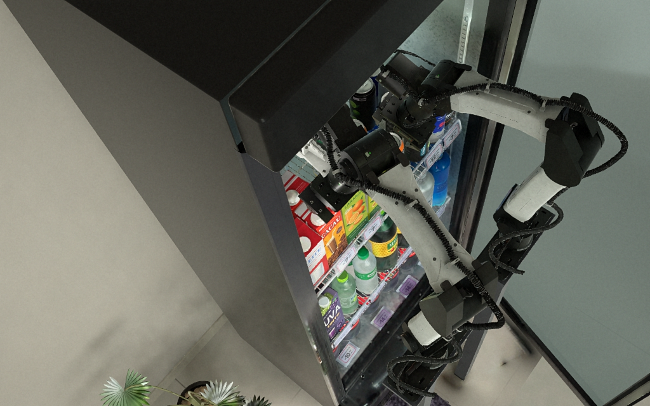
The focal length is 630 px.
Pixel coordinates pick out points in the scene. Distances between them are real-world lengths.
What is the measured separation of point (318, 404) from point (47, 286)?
3.893ft

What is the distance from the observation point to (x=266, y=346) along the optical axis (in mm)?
2153

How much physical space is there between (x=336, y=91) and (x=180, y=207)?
638 mm

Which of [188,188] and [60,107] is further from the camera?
[60,107]

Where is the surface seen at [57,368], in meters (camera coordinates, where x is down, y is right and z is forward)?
(0.482, -0.777, 1.832)

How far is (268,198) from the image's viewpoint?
0.87 metres

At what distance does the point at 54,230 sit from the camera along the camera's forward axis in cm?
151.0

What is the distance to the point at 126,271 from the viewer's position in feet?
6.04

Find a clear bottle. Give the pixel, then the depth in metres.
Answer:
(365, 276), 1.694 metres

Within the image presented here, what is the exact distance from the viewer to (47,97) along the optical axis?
128.4 cm

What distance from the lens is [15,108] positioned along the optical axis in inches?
48.72

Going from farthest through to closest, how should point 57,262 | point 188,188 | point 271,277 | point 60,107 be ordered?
point 57,262 > point 60,107 > point 271,277 > point 188,188

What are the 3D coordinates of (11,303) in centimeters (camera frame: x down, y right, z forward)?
(24.4, -76.0, 152.8)

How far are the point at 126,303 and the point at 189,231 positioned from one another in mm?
631

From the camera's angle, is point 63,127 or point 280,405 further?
point 280,405

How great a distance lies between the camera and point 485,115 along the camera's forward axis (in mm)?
1066

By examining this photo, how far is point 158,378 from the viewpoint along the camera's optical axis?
7.859 feet

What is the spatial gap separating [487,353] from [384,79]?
5.240 ft

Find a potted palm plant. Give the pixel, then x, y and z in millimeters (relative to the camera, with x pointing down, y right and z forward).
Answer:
(216,398), at (530, -296, 1714)
